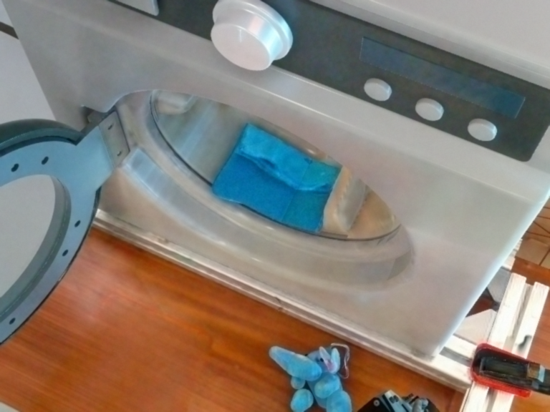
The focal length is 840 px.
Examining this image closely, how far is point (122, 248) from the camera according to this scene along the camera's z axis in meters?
0.897

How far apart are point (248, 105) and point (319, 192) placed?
262 mm

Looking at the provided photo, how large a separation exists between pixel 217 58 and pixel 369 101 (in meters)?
0.102

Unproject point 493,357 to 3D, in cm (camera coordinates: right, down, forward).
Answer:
(20.2, 14.1, 78.0)

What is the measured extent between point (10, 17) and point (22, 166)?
0.345 ft

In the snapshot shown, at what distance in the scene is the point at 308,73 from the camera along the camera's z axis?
511 millimetres

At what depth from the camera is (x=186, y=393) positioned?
0.830 m

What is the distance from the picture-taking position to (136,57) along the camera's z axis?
0.557 metres

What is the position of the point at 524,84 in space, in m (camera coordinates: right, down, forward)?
(0.128, -0.063, 0.432)

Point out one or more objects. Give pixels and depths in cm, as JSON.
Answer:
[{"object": "grey washing machine dial", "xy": [244, 32], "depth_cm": 46.9}, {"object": "blue plush toy", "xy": [326, 385], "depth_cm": 78.5}, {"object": "blue folded cloth", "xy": [263, 187], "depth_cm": 79.7}]

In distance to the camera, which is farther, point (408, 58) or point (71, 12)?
point (71, 12)

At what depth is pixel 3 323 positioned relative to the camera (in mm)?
723

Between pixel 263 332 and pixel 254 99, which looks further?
pixel 263 332

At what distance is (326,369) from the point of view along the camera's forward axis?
0.804 meters

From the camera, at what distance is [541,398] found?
0.827 m

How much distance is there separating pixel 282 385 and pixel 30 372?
0.252 meters

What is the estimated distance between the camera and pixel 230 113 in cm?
80.8

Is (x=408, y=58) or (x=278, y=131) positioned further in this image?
(x=278, y=131)
